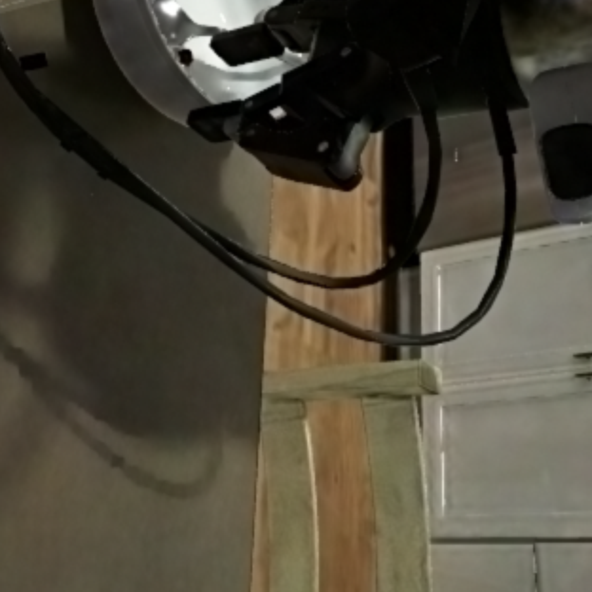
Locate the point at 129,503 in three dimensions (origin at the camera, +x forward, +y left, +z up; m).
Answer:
(0.498, 0.091, -0.113)

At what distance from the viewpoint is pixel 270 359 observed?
225.9cm

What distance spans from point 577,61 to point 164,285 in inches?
11.18

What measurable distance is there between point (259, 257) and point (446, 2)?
11.9 cm

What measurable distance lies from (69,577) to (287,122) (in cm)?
25.3

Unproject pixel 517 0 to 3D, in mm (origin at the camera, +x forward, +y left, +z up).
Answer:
(352, -84, 113)

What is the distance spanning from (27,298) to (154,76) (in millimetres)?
139

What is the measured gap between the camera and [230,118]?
0.462m

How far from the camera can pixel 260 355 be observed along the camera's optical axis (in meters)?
0.625

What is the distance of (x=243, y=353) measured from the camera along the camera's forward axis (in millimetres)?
609

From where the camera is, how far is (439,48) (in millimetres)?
308

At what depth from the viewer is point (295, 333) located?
2373mm

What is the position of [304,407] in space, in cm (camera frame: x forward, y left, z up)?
(79.9, -0.6, -9.5)

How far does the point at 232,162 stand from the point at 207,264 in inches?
3.37

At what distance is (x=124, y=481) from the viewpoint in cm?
49.7

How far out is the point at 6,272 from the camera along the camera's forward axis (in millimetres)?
449

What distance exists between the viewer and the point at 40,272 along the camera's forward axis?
46.8cm
